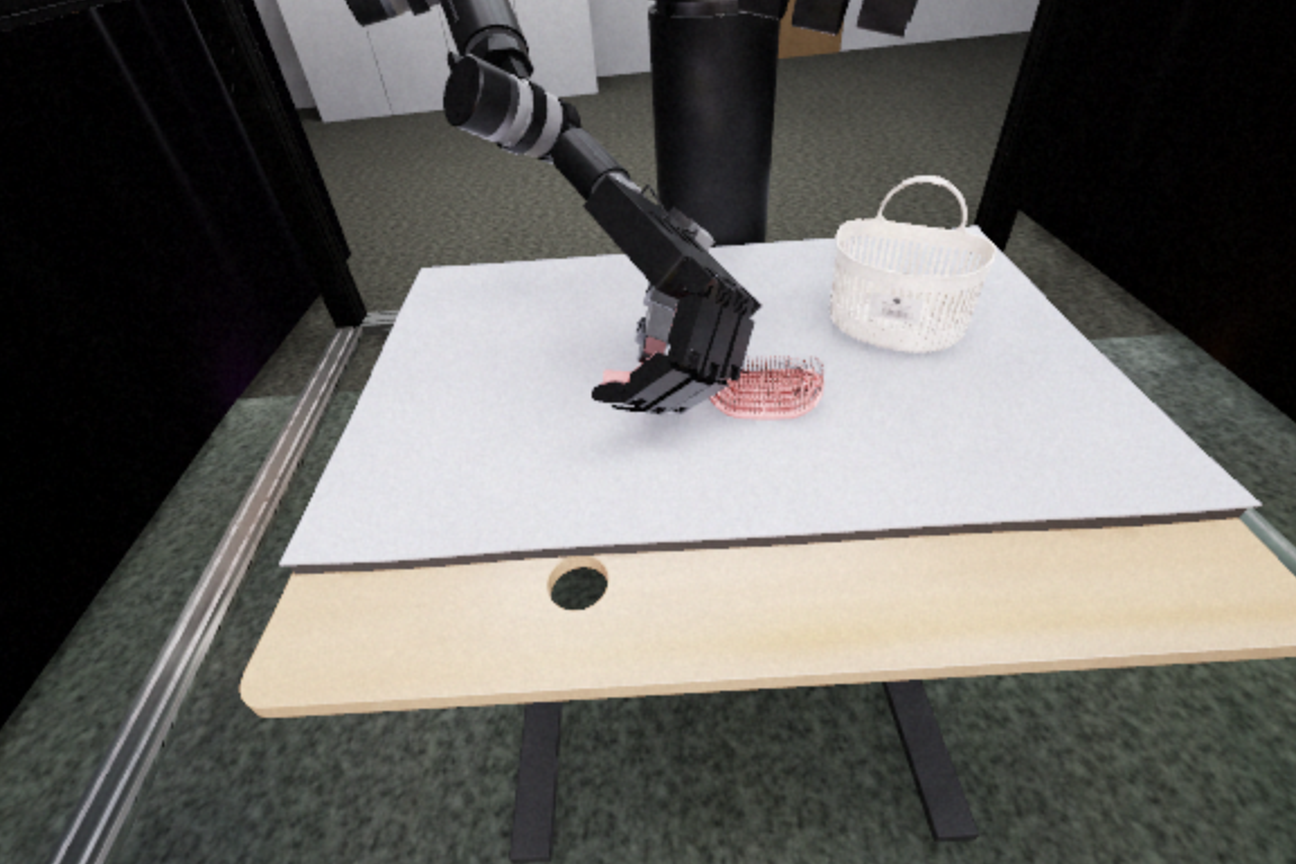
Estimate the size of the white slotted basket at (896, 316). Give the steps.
Actual size ≈ 18.9 cm
Opposite edges: (876, 346), (942, 178)
Apparent size = √((942 − 876)² + (346 − 178)²) = 180 px
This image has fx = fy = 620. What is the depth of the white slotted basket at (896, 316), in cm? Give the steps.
Distance from the camera = focal length × actual size ÷ apparent size = 620 × 18.9 ÷ 180 = 65.1 cm
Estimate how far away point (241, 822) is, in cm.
96.2
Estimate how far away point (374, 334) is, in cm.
200.3
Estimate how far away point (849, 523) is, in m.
0.510
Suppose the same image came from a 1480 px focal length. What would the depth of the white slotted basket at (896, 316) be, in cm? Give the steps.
Distance from the camera = focal length × actual size ÷ apparent size = 1480 × 18.9 ÷ 180 = 155.4 cm
